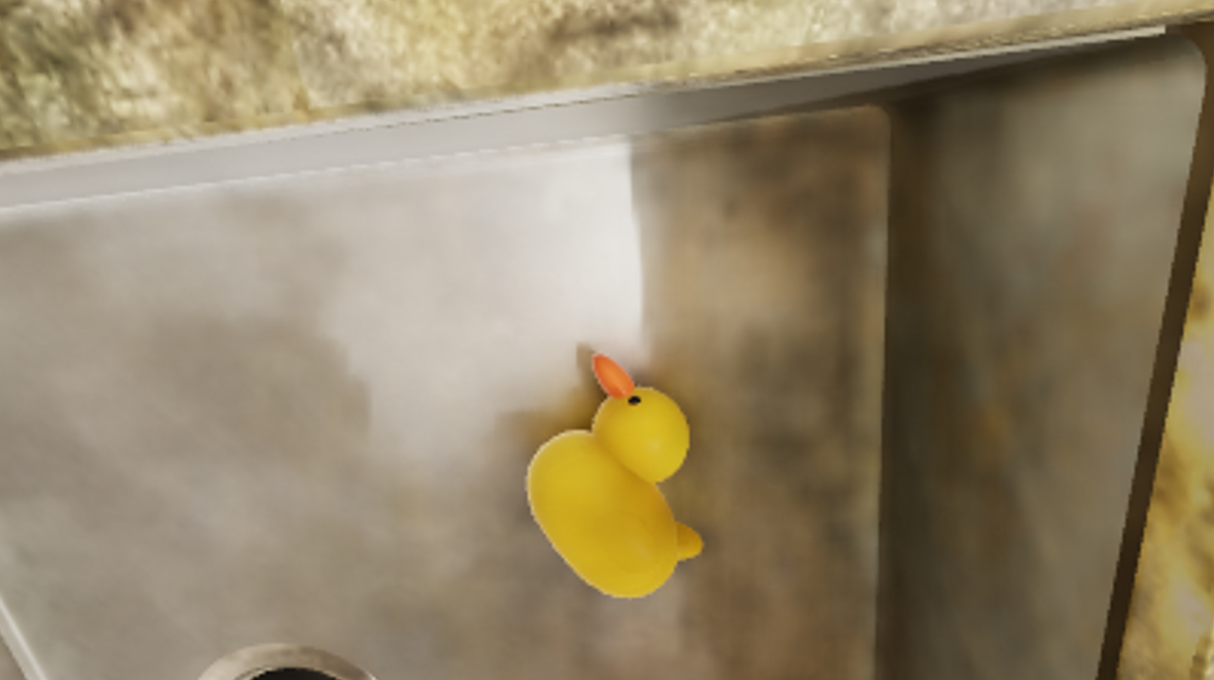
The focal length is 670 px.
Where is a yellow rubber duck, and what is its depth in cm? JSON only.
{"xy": [574, 486], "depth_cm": 22.9}
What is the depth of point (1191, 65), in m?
0.101
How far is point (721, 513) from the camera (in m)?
0.283
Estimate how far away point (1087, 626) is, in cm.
14.2
